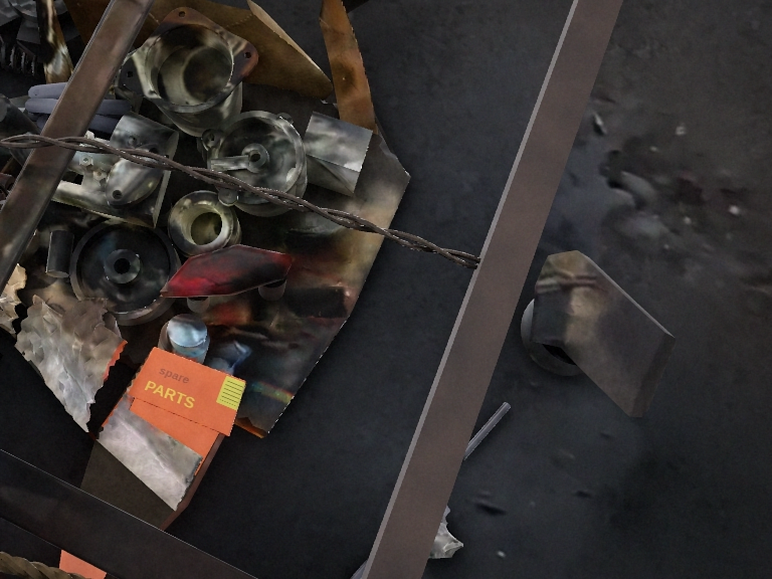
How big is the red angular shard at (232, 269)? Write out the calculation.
Physical span ≈ 7.9 cm
Endpoints: (161, 289), (288, 255)
Apparent span = √((288 − 161)² + (289 − 255)²) = 131 px
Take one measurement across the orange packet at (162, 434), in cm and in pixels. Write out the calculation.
Physical span ≈ 6.5 cm
Endpoints: (111, 409), (211, 459)
Apparent span = √((211 − 111)² + (459 − 409)²) = 112 px
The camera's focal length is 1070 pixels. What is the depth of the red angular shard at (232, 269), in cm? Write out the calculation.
Depth = focal length × physical span / apparent span = 1070 × 7.9 / 131 = 64.5 cm
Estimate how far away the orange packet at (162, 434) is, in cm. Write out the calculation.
Depth = focal length × physical span / apparent span = 1070 × 6.5 / 112 = 62.1 cm
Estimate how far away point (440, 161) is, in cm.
74.3
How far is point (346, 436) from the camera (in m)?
0.678
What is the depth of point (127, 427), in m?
0.613
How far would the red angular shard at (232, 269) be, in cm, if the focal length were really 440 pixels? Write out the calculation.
Depth = focal length × physical span / apparent span = 440 × 7.9 / 131 = 26.5 cm
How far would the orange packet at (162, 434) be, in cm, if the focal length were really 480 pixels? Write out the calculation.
Depth = focal length × physical span / apparent span = 480 × 6.5 / 112 = 27.9 cm
